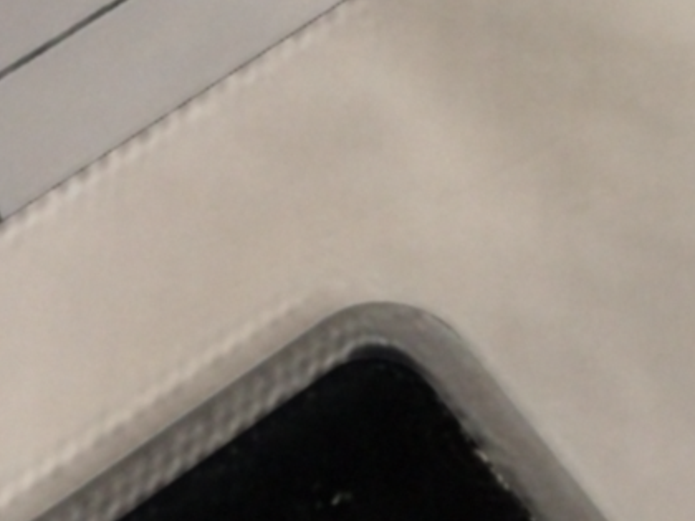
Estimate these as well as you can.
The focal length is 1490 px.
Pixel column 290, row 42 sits twenty-one centimetres from the camera.
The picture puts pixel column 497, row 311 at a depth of twenty centimetres.
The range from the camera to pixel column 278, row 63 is twenty-one centimetres.
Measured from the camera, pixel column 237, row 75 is twenty-one centimetres away.
